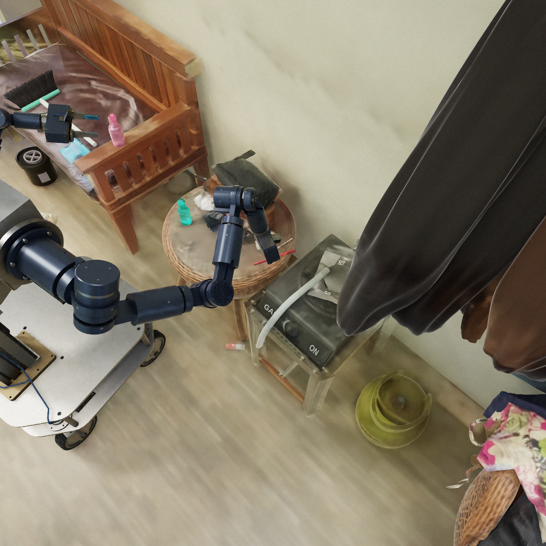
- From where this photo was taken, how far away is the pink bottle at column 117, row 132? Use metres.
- about 1.7 m
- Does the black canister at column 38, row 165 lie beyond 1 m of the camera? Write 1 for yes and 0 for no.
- 1
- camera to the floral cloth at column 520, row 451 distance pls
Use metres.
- about 1.0 m
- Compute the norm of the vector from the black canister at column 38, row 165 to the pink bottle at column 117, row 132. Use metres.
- about 0.9 m
